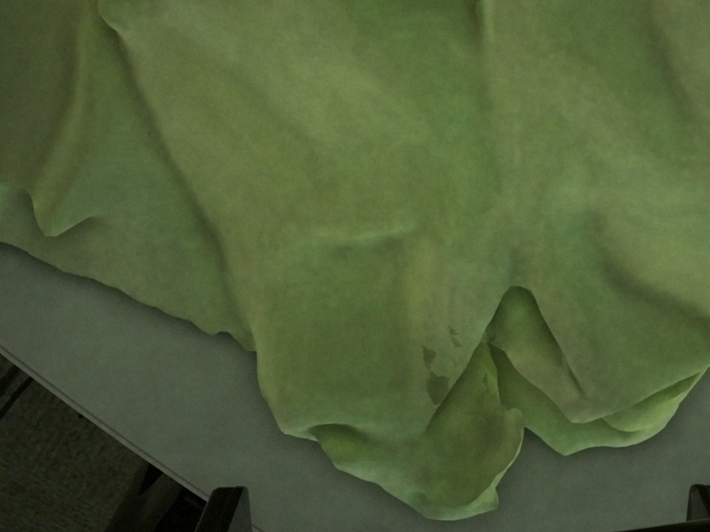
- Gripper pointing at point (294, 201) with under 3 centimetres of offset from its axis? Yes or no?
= no
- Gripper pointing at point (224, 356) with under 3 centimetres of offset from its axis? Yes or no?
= no
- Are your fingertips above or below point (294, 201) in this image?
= below
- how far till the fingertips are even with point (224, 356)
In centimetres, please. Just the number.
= 3.4
